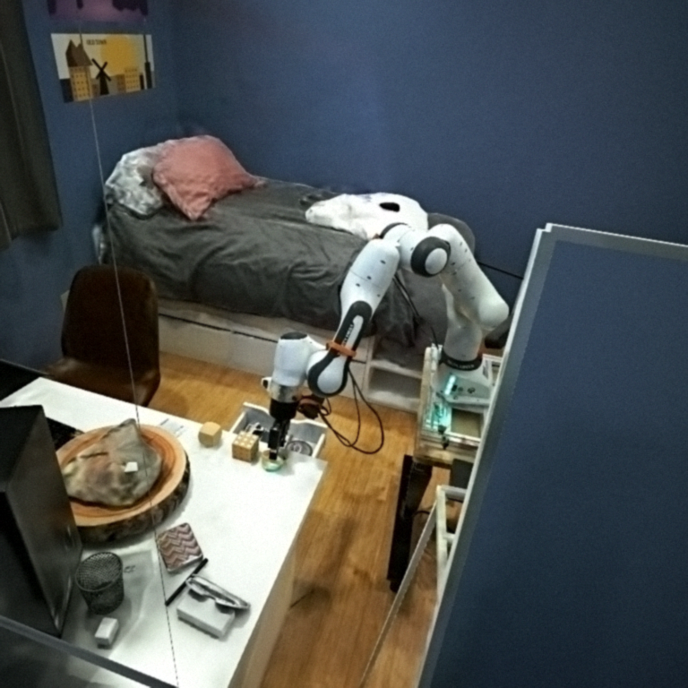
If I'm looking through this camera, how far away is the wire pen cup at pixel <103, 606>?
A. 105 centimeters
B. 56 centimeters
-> A. 105 centimeters
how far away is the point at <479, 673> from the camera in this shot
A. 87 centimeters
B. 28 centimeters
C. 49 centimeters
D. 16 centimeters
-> A. 87 centimeters
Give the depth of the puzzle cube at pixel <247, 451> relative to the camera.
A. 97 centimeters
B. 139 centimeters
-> B. 139 centimeters
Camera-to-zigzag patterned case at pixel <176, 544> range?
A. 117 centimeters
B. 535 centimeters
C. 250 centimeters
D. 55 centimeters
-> A. 117 centimeters
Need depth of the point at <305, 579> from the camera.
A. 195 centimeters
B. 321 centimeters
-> A. 195 centimeters
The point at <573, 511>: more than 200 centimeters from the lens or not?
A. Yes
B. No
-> B. No
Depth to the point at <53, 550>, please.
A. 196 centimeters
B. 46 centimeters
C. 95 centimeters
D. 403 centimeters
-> C. 95 centimeters
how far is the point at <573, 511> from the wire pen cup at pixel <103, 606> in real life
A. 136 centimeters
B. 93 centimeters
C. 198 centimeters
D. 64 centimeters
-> B. 93 centimeters
